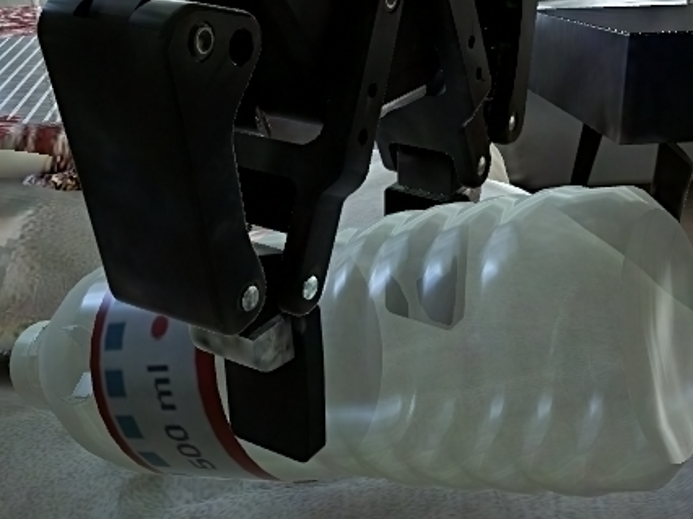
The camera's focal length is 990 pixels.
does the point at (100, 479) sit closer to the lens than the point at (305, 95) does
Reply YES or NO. NO.
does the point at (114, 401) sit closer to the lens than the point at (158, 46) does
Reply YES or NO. NO.
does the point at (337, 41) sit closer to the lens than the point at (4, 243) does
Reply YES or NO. YES.
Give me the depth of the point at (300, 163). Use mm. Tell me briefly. About 185 mm from the camera.
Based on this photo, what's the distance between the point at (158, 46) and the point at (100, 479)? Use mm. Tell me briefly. Straight line: 218 mm.
